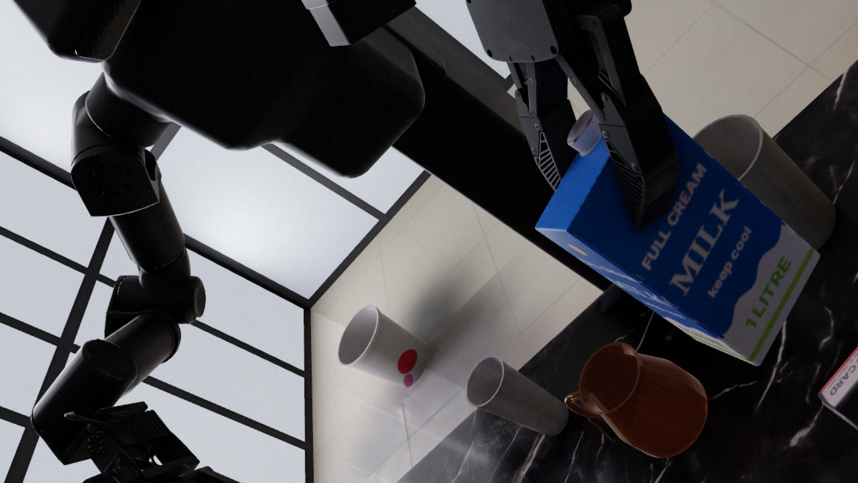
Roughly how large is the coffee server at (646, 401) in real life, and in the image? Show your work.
Actual span ≈ 13.6 cm
Endpoints: (585, 364), (700, 433)
Span in pixels = √((700 - 585)² + (433 - 364)²) = 134 px
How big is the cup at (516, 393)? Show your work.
Actual span ≈ 13.7 cm
Endpoints: (469, 375), (568, 414)
Span in pixels = √((568 - 469)² + (414 - 375)²) = 106 px
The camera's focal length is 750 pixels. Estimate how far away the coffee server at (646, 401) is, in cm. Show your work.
Distance = focal length · actual span / span in pixels = 750 · 13.6 / 134 = 76.1 cm
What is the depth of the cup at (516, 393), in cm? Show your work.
Distance = focal length · actual span / span in pixels = 750 · 13.7 / 106 = 96.9 cm
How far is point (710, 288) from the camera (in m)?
0.496
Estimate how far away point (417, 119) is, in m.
1.177
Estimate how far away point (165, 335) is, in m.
1.096
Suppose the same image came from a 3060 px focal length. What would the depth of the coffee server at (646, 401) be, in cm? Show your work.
Distance = focal length · actual span / span in pixels = 3060 · 13.6 / 134 = 310.6 cm
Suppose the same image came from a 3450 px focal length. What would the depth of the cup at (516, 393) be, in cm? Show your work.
Distance = focal length · actual span / span in pixels = 3450 · 13.7 / 106 = 445.9 cm
